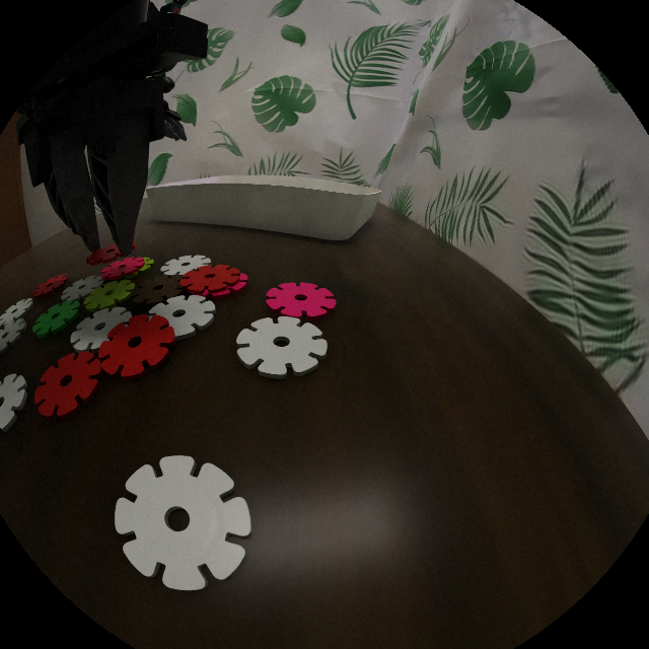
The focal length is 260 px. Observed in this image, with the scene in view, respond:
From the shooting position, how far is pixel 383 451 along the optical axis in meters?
0.06

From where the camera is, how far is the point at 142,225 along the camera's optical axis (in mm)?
233

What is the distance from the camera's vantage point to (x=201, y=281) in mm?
117

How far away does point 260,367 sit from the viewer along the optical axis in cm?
7.8

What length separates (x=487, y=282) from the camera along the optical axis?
180 mm

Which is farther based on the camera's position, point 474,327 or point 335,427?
point 474,327

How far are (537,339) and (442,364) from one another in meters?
0.09

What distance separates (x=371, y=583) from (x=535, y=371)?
0.11 metres

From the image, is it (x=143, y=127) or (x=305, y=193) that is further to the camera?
(x=305, y=193)

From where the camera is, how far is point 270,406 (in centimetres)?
6.9

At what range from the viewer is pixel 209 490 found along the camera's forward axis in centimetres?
4.4

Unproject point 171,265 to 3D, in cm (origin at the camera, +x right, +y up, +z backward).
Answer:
(-9.3, 3.6, -13.7)

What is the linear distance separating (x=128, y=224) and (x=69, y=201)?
0.05m

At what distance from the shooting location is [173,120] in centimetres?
32.2

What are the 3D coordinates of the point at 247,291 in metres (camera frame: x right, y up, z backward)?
(-0.037, 0.016, -0.122)

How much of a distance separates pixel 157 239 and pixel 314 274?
15.4 centimetres

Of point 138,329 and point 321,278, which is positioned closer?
point 138,329
